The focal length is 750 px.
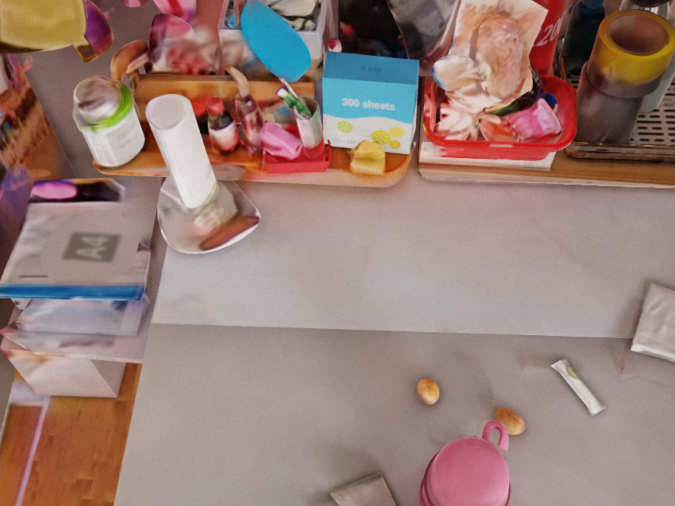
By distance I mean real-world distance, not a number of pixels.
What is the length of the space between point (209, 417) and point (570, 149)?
0.68m

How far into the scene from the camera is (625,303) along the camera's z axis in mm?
1065

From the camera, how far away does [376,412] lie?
99.0cm

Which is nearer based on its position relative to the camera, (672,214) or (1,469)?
(672,214)

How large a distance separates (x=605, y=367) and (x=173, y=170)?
645 millimetres

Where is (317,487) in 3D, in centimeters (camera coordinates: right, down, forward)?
(-2.6, 29.4, 93.8)

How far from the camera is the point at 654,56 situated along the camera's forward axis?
1.03 metres

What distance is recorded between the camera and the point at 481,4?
3.313 feet

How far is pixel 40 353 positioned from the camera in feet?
3.84

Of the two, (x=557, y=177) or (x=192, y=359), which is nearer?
(x=192, y=359)

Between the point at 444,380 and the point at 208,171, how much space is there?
1.478 ft

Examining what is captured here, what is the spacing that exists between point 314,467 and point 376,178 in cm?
44.8

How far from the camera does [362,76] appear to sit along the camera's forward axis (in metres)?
1.07

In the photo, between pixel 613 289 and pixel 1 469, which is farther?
pixel 1 469

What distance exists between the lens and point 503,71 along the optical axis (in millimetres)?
1005

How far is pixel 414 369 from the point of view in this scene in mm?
1022

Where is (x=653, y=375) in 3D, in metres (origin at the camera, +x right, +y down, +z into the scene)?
(0.416, 0.162, 1.005)
